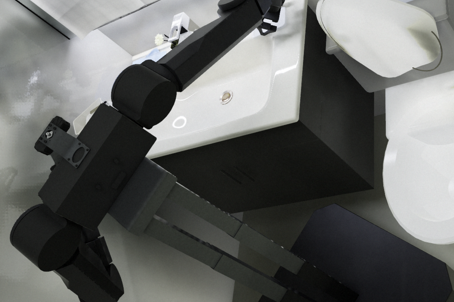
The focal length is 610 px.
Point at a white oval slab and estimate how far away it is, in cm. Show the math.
Pixel: (368, 39)
Edges: (315, 12), (438, 54)
Size in the image = sqrt((438 - 315)**2 + (54 - 12)**2) = 130 px
True size ~ 40.2 cm
Depth = focal length * true size / size in the image = 610 * 40.2 / 130 = 188.6 cm
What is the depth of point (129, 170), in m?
1.43
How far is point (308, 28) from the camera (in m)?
2.04
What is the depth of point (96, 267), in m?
1.55
